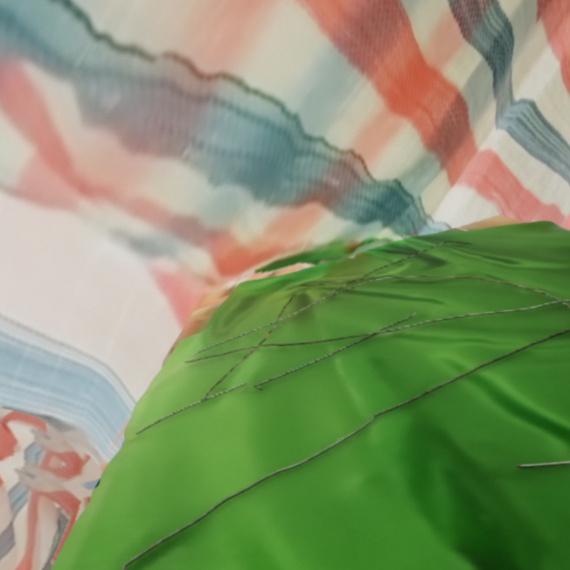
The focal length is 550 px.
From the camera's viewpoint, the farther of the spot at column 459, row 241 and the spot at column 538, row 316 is the spot at column 459, row 241.
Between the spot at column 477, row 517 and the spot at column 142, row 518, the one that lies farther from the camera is the spot at column 142, row 518.
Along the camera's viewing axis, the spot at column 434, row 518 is 227 mm out.
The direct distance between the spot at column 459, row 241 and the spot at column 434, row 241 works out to 52 mm.
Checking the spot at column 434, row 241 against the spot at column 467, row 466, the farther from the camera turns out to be the spot at column 434, row 241.
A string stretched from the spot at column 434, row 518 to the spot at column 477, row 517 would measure 17 mm.
